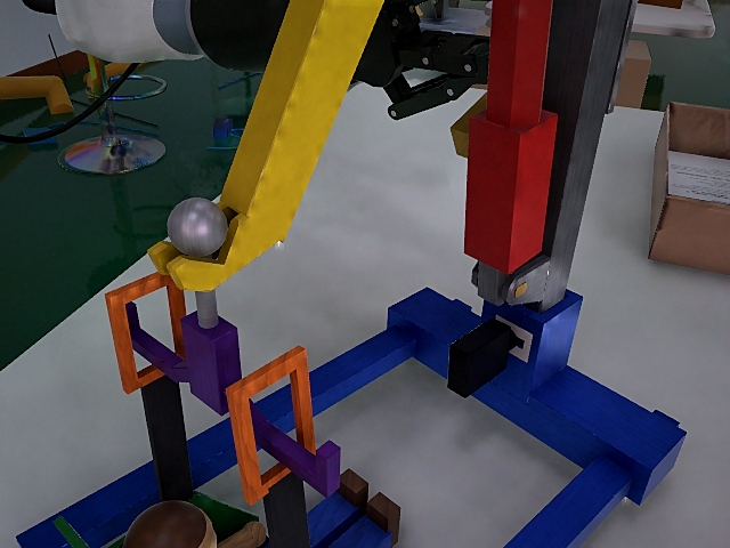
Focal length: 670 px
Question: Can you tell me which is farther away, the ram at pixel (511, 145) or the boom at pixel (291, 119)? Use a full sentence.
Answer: Checking the ram at pixel (511, 145) against the boom at pixel (291, 119), the farther from the camera turns out to be the ram.

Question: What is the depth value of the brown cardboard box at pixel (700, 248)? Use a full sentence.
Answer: The brown cardboard box at pixel (700, 248) lies at roughly 484 millimetres from the camera.

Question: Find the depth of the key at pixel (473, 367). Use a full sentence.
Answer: The camera is separated from the key at pixel (473, 367) by 281 millimetres.

